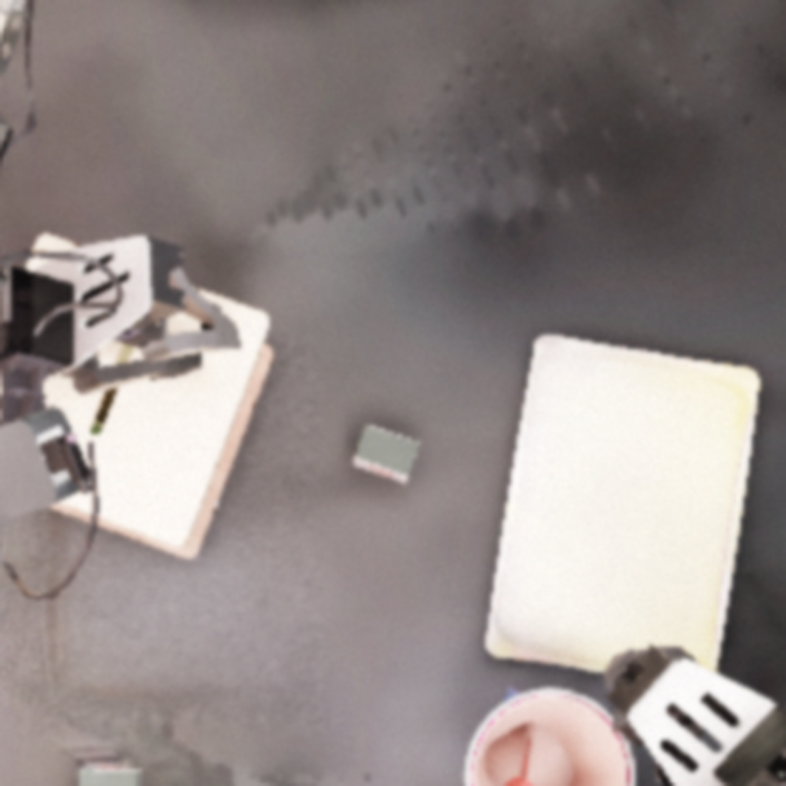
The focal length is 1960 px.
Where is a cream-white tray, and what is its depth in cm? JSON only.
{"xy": [620, 492], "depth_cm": 123.1}
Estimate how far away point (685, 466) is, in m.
1.231
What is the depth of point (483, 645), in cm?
122.8
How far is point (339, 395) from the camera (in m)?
1.257
